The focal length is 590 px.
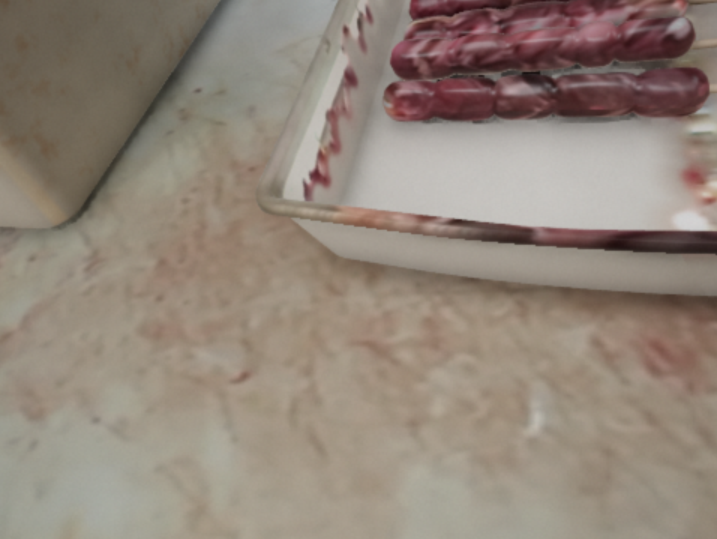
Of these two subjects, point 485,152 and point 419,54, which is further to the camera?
point 419,54

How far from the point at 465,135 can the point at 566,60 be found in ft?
0.210

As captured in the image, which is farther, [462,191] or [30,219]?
[30,219]

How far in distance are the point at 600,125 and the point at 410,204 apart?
0.098 metres

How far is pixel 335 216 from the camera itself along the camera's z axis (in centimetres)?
21.7

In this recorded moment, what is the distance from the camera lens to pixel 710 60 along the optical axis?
29.0 cm

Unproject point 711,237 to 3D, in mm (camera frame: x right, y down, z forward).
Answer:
(104, -9, 175)

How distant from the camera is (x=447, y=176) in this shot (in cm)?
28.1

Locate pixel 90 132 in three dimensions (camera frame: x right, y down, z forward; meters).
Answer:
(-0.152, -0.078, 0.332)

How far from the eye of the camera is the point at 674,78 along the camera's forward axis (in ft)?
0.844

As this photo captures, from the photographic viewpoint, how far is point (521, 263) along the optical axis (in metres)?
0.218

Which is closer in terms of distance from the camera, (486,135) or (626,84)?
(626,84)

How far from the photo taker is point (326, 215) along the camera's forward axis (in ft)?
0.715

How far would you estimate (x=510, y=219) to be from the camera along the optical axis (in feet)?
0.842

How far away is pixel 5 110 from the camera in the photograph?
0.913 ft

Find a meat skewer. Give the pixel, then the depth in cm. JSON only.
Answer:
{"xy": [639, 33], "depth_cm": 28.2}

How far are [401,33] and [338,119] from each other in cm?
11.1

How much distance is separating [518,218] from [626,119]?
0.078 m
